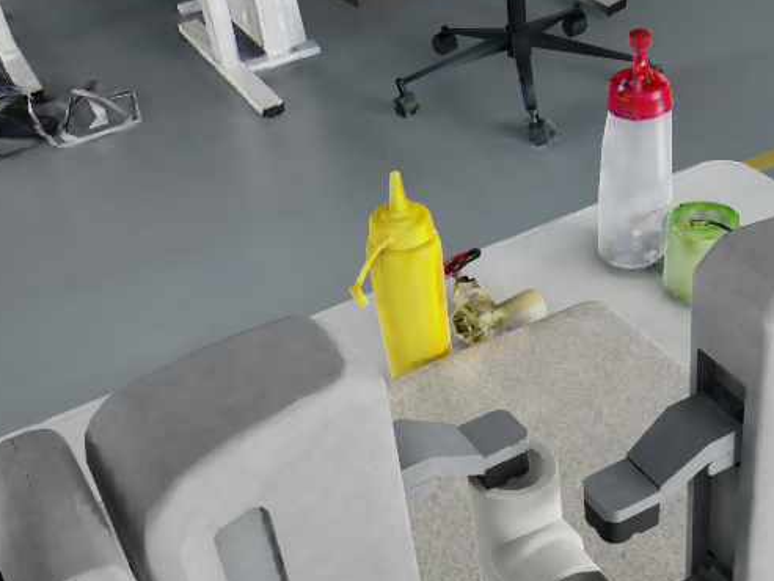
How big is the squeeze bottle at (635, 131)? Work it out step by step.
Actual size ≈ 19.3 cm
Endpoints: (633, 268), (637, 28)
Apparent size = sqrt((637 - 633)^2 + (268 - 28)^2) = 240 px
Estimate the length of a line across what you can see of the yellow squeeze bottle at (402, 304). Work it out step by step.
Actual size ≈ 4.7 cm
Endpoints: (376, 310), (445, 297)
Apparent size = sqrt((445 - 376)^2 + (310 - 297)^2) = 70 px
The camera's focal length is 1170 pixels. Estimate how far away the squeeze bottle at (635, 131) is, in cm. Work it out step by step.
Depth = focal length * actual size / apparent size = 1170 * 19.3 / 240 = 94.1 cm
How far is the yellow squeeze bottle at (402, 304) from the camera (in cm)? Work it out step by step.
Depth = focal length * actual size / apparent size = 1170 * 4.7 / 70 = 78.6 cm
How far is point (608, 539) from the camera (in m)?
0.35
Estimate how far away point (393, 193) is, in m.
0.74
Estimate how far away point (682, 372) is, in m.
0.78
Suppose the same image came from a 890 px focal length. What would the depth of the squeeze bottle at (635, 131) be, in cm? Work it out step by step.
Depth = focal length * actual size / apparent size = 890 * 19.3 / 240 = 71.6 cm
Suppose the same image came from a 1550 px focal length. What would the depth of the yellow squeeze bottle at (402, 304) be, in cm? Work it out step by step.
Depth = focal length * actual size / apparent size = 1550 * 4.7 / 70 = 104.1 cm
